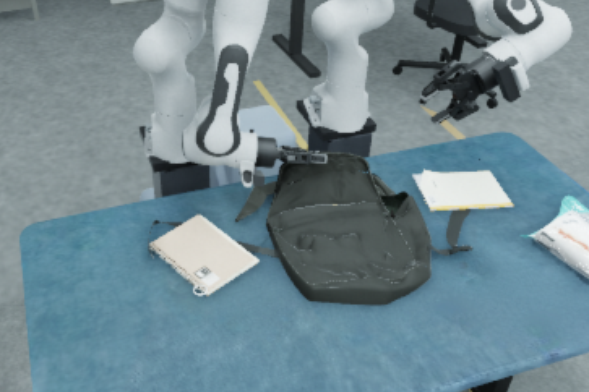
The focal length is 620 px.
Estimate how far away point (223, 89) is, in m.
1.321
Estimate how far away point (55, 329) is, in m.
1.258
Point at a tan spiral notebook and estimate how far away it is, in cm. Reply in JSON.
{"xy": [195, 250], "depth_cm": 142.6}
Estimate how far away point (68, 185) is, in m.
2.930
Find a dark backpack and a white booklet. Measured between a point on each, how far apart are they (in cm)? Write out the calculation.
Dark backpack: pixel (365, 227), depth ≈ 145.2 cm
White booklet: pixel (448, 195), depth ≈ 158.4 cm
Difference across the image ≈ 24.9 cm
Depth difference = 158.4 - 145.2 = 13.2 cm
Straight-line distance = sqrt(difference across the image^2 + depth difference^2) = sqrt(24.9^2 + 13.2^2) = 28.2 cm
